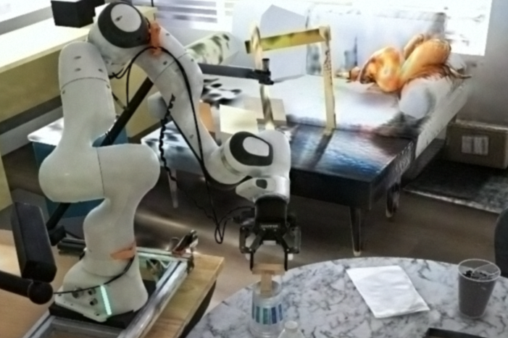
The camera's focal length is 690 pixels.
Looking at the picture, what's the actual width of the dark filled plastic cup at (474, 301) in metres?
0.08
How long is the dark filled plastic cup at (474, 301) in metres?
0.14
How far away does the dark filled plastic cup at (474, 301) sit from the point where this was shot in metres?
1.63
